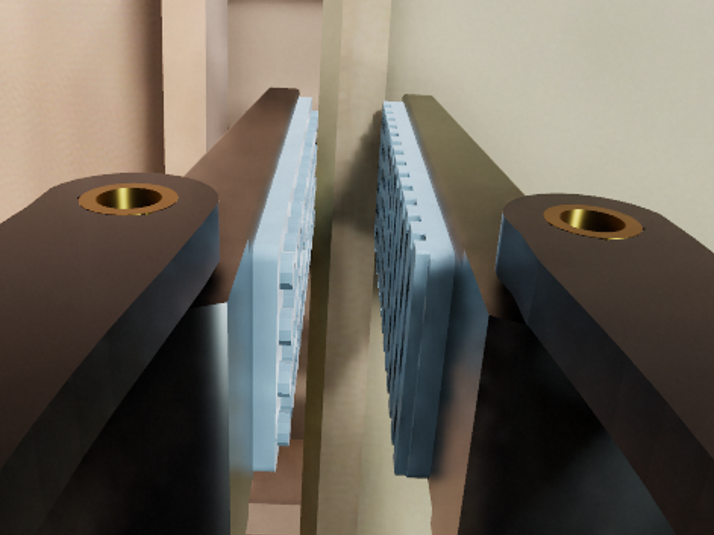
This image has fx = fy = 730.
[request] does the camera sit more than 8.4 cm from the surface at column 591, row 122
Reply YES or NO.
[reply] YES
